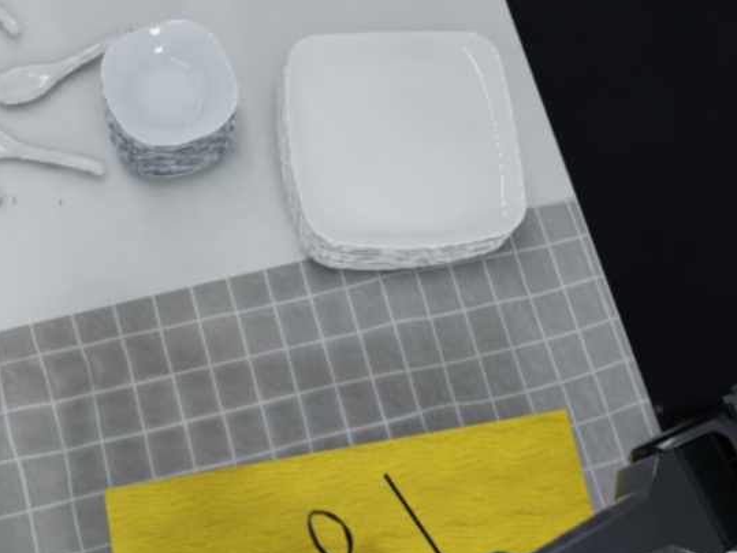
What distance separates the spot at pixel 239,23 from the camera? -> 121.0 cm
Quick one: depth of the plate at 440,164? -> 113.2 cm
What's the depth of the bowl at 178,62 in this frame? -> 110.0 cm
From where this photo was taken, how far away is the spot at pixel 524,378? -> 114.3 cm
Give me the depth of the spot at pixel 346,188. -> 110.4 cm
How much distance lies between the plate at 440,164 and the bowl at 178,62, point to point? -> 28.4 cm
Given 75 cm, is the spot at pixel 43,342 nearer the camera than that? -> nope
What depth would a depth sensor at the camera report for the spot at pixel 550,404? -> 114.0 cm
